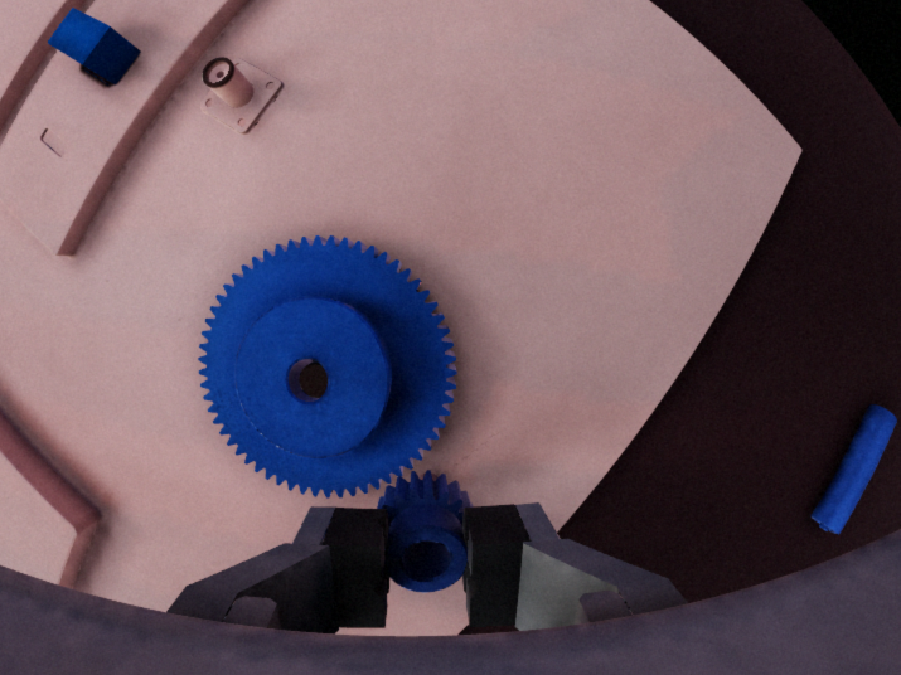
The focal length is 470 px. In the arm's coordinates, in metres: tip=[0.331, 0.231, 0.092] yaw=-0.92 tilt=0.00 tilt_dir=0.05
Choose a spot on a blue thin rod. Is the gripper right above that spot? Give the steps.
Blue thin rod: at (834, 519)
Going straight down, the gripper lands at: (425, 512)
Error right in the picture ≈ 0.148 m
Error up in the picture ≈ -0.030 m
Picture right, in the arm's axes = (cos(yaw), sin(yaw)) = (cos(-0.92), sin(-0.92)) = (0.606, -0.796)
Picture up, in the arm's axes = (-sin(yaw), cos(yaw)) = (0.796, 0.606)
Move = error right · picture right + error up · picture up = 0.148 · (0.606, -0.796) + (-0.030) · (0.796, 0.606) = (0.066, -0.136) m
Target = tip + move = (0.331, 0.231) + (0.066, -0.136) = (0.397, 0.095) m
Length of the move = √(0.066² + (-0.136)²) = 0.151 m
Lined up (within 0.02 m)? 0.151 ≥ 0.02, so no
